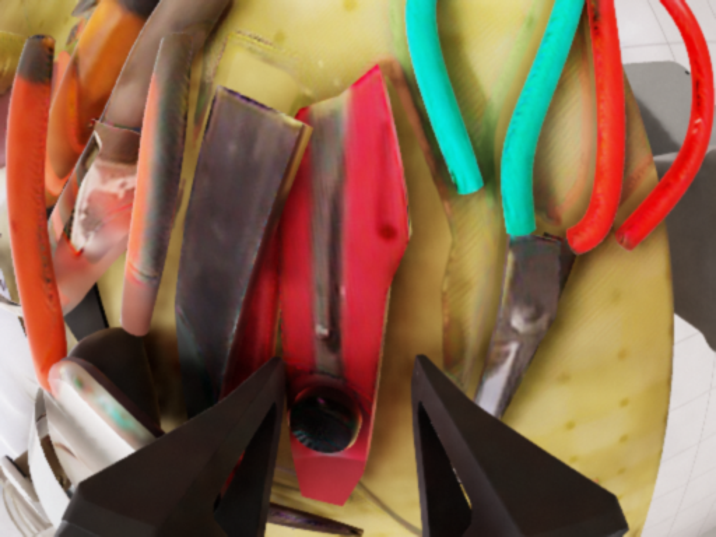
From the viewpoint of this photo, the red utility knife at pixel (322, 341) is 10.5 cm away.
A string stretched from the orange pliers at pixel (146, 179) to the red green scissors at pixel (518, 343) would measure 11.7 cm.
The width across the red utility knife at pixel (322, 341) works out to 3.3 cm.
